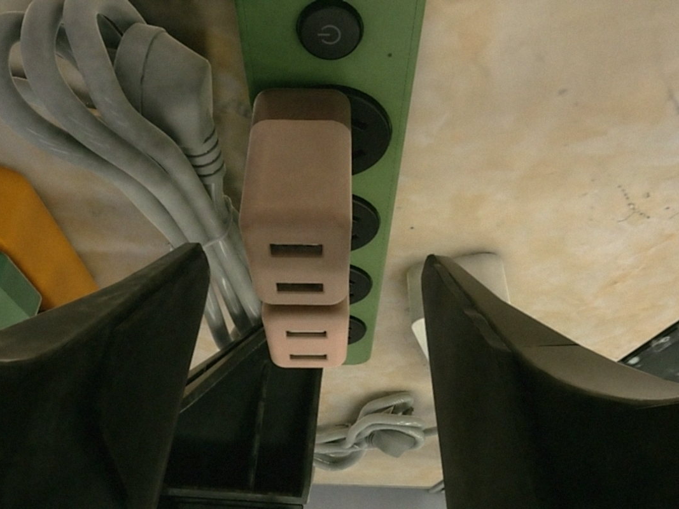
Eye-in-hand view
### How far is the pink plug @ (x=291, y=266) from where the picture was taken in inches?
5.4

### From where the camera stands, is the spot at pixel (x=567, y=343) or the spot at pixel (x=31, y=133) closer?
spot at pixel (x=567, y=343)

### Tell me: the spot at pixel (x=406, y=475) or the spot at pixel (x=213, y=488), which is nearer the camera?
spot at pixel (x=213, y=488)

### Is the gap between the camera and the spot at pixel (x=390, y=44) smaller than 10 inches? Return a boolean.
true

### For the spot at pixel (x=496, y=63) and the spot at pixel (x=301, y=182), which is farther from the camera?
spot at pixel (x=496, y=63)

